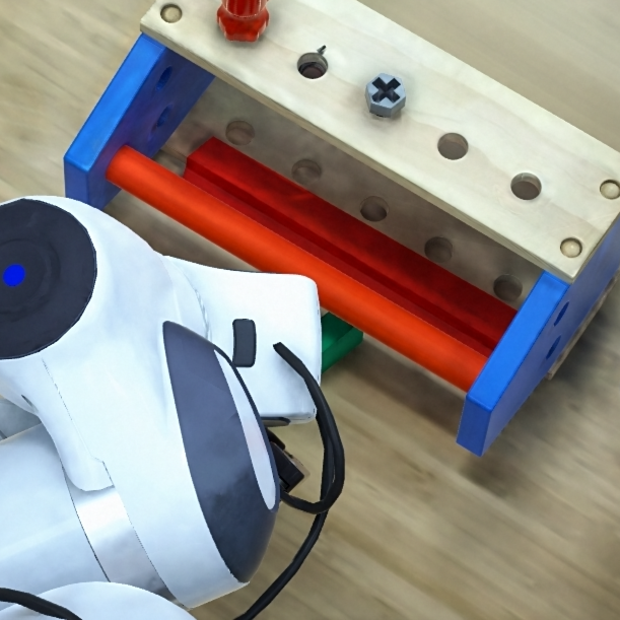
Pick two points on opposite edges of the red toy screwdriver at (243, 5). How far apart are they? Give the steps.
Physical size ≈ 2.1 cm
Edges: (221, 4), (265, 6)
Size in the image = √((265 - 221)² + (6 - 4)²) = 44 px
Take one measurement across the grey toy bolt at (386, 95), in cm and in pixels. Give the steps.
Physical size ≈ 2.0 cm
Edges: (365, 92), (405, 98)
Size in the image = √((405 - 365)² + (98 - 92)²) = 40 px
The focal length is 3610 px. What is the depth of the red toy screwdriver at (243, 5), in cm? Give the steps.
Distance from the camera = focal length × physical size / size in the image = 3610 × 2.1 / 44 = 172.3 cm
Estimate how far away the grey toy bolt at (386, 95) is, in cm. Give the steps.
Distance from the camera = focal length × physical size / size in the image = 3610 × 2.0 / 40 = 180.5 cm
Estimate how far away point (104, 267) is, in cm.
144.1
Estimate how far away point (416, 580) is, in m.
1.761
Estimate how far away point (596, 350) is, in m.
1.820
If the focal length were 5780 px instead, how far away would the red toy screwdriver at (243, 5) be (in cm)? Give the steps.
Distance from the camera = focal length × physical size / size in the image = 5780 × 2.1 / 44 = 275.9 cm
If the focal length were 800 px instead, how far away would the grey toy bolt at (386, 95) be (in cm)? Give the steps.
Distance from the camera = focal length × physical size / size in the image = 800 × 2.0 / 40 = 40.0 cm
